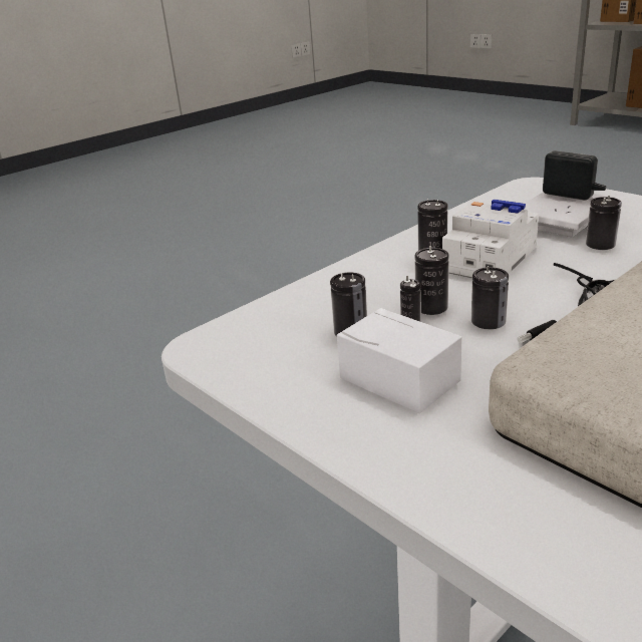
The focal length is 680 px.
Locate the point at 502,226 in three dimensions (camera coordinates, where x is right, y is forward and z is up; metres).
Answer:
(0.173, 0.654, 0.091)

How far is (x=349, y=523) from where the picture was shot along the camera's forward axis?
1.372 metres

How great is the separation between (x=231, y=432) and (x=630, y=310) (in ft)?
4.161

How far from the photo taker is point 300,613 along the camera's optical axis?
119.6 cm

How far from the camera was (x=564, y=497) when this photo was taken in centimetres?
41.0

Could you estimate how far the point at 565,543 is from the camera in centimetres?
38.0

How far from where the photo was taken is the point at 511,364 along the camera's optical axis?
1.493 feet

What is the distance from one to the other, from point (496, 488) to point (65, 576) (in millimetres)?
1137

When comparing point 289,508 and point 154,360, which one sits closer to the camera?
point 289,508

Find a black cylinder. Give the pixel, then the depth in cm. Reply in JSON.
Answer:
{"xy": [496, 294], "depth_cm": 56.9}

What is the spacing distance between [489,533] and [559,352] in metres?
0.139

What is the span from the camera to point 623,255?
0.696 metres

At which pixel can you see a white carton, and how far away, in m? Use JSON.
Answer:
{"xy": [401, 348], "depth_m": 0.496}

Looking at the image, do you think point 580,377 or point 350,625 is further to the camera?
point 350,625

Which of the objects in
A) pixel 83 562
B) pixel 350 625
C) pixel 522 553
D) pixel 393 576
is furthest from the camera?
pixel 83 562

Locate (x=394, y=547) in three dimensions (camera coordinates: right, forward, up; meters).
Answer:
(0.141, 1.309, -0.433)

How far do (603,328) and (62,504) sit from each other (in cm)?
131.7

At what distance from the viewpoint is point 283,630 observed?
46.02 inches

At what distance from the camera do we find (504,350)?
1.827 feet
